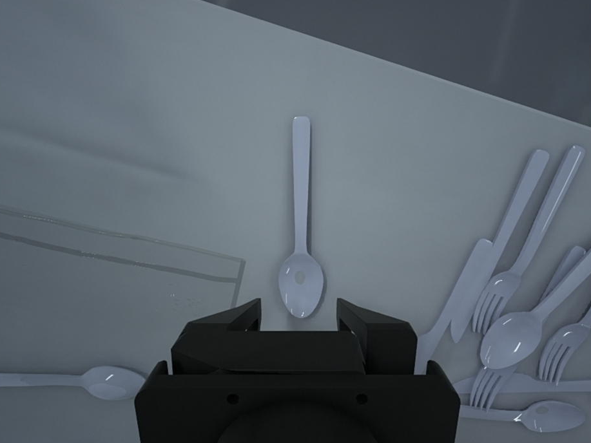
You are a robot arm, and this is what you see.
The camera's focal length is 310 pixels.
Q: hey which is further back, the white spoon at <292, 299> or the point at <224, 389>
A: the white spoon at <292, 299>
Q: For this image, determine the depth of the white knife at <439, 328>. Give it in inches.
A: 10.0in
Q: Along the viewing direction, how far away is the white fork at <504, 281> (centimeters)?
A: 24.1cm
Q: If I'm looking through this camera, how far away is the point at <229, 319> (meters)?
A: 0.137m
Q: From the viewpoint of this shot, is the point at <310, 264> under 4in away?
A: no
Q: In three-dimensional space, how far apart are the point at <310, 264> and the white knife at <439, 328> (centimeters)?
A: 11.8cm
